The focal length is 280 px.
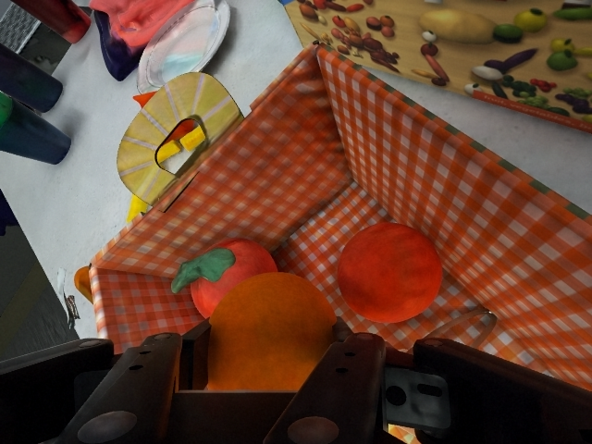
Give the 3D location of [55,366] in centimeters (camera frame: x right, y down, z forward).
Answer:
(-5.9, 3.6, 6.9)

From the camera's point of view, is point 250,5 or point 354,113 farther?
point 250,5

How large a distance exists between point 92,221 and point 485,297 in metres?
0.423

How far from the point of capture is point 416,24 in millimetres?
176

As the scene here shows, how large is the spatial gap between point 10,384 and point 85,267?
25.4 cm

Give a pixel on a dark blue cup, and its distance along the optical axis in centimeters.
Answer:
[24, 123], 39.7 centimeters

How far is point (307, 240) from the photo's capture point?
21.3 cm

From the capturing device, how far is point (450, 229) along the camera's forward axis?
0.432 feet

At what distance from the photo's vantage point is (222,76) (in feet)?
1.100

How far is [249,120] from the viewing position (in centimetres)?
14.7

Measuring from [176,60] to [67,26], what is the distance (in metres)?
0.385

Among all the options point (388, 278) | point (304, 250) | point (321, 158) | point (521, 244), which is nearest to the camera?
point (521, 244)

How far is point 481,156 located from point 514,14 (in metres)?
0.101

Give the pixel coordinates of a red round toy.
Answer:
[407, 276]

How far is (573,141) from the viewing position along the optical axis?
0.165 metres

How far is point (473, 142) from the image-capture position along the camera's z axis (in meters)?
0.094

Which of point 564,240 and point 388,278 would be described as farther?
point 388,278

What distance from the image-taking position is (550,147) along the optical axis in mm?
169

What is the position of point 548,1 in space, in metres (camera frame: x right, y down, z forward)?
(0.111, -0.096, 0.123)
